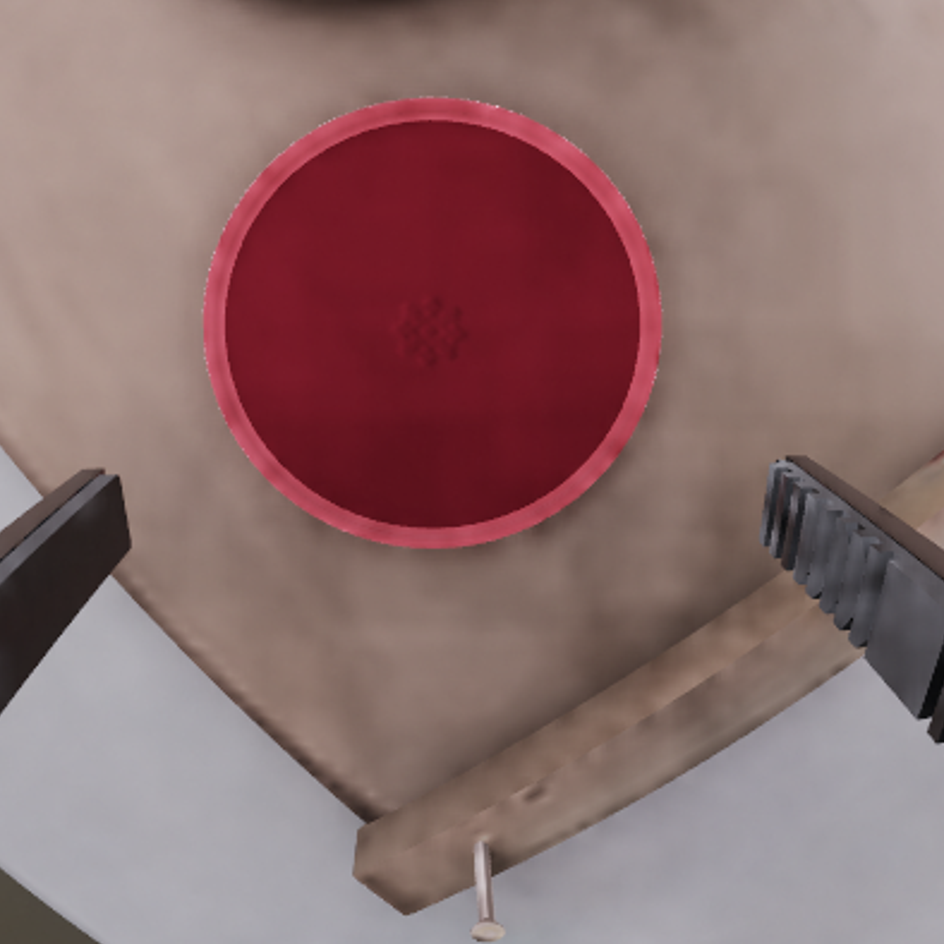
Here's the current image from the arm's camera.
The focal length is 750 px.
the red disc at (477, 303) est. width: 91 millimeters
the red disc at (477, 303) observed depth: 141 millimeters
